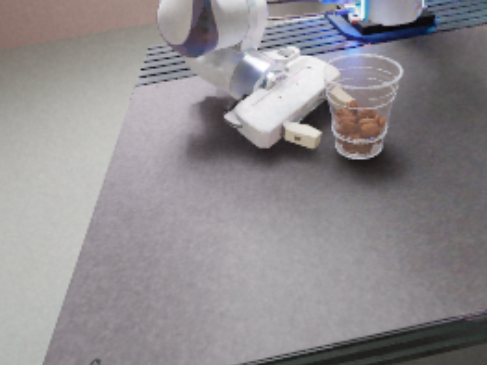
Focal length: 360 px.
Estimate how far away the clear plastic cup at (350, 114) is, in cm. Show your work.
Real size ≈ 14.1 cm
Edges: (340, 153), (367, 53)
Apparent size = √((367 - 340)² + (153 - 53)²) = 104 px
Depth = focal length × real size / apparent size = 360 × 14.1 / 104 = 48.8 cm
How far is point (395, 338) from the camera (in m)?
0.317
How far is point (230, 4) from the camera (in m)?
0.510
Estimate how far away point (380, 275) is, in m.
0.358
